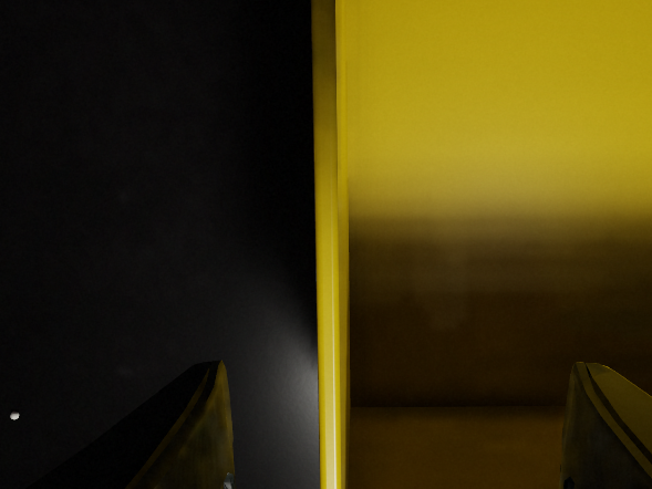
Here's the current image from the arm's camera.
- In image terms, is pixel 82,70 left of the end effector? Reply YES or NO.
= YES
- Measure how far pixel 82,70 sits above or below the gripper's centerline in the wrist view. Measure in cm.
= up: 0.4
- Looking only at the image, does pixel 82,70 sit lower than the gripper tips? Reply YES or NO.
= NO
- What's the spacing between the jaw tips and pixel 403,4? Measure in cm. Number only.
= 10.6
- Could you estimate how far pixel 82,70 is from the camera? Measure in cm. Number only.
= 18.7
